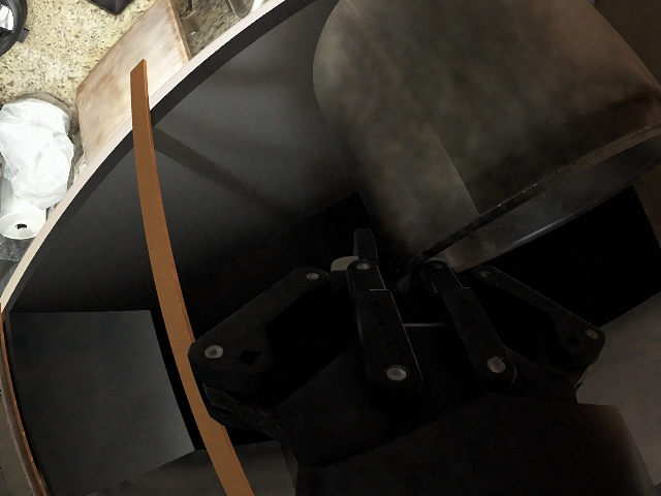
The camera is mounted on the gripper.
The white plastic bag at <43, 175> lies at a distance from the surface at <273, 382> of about 0.912 meters.
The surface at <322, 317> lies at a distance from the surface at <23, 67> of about 0.986 meters.
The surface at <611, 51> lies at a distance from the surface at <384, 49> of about 0.091 meters.
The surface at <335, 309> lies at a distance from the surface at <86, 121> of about 0.878 meters.
